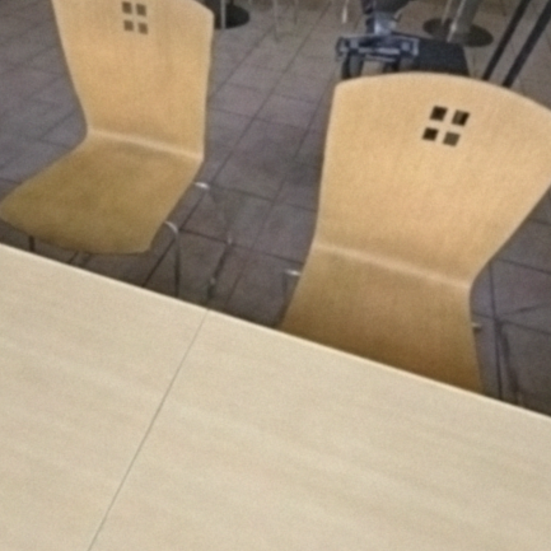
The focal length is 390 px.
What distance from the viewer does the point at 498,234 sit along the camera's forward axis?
0.787m

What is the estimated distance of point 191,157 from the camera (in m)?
1.097

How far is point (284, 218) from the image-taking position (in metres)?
1.602

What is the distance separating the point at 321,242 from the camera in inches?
36.28

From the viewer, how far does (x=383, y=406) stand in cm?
40.6

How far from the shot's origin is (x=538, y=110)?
641mm

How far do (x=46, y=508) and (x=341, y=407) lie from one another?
0.274 meters

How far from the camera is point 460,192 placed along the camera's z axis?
76.8cm

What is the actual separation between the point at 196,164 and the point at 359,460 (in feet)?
3.045

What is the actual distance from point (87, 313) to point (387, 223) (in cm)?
64.2

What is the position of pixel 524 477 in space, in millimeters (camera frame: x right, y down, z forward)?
(229, 182, 378)

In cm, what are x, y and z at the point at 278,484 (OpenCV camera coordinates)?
(0.1, 18.0, 35.6)

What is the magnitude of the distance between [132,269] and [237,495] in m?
1.167

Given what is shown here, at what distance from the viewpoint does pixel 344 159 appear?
77.2 cm
